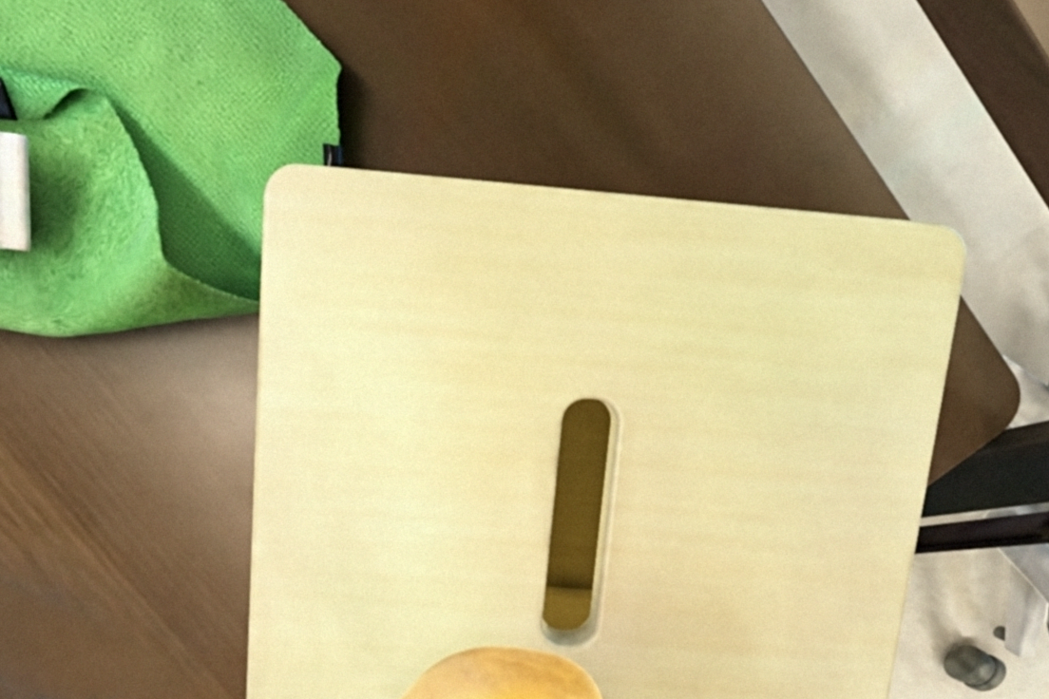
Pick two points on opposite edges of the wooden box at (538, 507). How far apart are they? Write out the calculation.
Real size ≈ 15.0 cm
Opposite edges: (253, 481), (915, 542)
Size in pixels = √((915 − 253)² + (542 − 481)²) = 665 px
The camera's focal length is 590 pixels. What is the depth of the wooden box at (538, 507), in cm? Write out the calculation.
Depth = focal length × real size ÷ size in pixels = 590 × 15.0 ÷ 665 = 13.3 cm
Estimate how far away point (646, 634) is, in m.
0.136
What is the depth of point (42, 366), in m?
0.235
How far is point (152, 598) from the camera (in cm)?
24.8
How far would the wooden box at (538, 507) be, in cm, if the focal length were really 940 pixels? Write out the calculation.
Depth = focal length × real size ÷ size in pixels = 940 × 15.0 ÷ 665 = 21.2 cm
